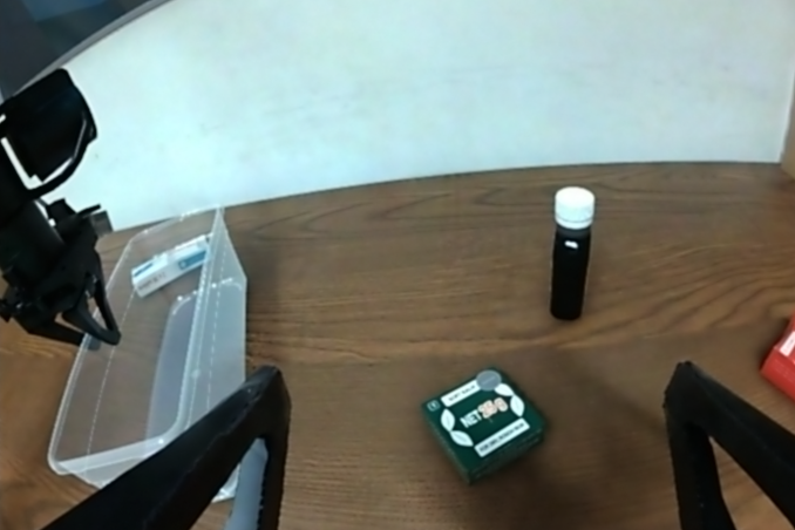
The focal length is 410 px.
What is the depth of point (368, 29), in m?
0.476
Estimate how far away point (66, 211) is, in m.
0.273
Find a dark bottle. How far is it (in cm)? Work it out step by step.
Position in the image: (572, 286)
Endpoints: (551, 270), (588, 273)
Apparent size = sqrt((588 - 551)^2 + (273 - 270)^2) = 37 px
Real size: about 3.1 cm
Distance from the camera = focal length * real size / apparent size = 410 * 3.1 / 37 = 34.4 cm
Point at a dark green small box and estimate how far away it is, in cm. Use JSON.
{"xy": [489, 420], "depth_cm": 26.0}
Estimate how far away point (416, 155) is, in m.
0.596
